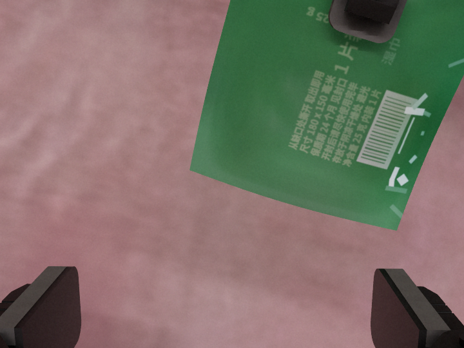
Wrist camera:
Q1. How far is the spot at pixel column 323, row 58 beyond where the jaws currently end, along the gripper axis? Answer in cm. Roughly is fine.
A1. 4 cm.

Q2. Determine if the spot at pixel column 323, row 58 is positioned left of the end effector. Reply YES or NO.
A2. NO.

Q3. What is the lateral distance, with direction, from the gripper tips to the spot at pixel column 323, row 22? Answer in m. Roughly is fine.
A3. Right by 0.03 m.

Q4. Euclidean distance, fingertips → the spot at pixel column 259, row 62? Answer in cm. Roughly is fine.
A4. 8 cm.

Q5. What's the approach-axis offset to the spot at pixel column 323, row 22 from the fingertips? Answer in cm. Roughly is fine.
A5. 4 cm.

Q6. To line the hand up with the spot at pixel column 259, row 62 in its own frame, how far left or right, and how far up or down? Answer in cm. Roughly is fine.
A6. Right by 1 cm and up by 6 cm.

